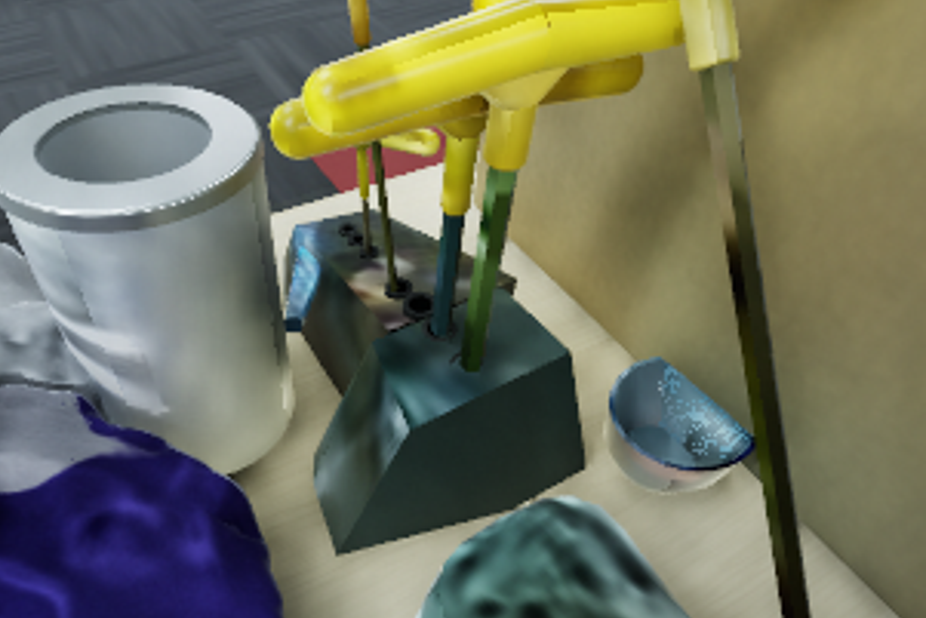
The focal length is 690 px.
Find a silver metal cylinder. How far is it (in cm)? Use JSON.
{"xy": [198, 330], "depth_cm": 25.9}
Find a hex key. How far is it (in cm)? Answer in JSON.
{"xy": [524, 69], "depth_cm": 18.5}
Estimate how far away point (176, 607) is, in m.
0.229
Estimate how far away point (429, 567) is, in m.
0.296
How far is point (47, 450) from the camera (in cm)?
23.1
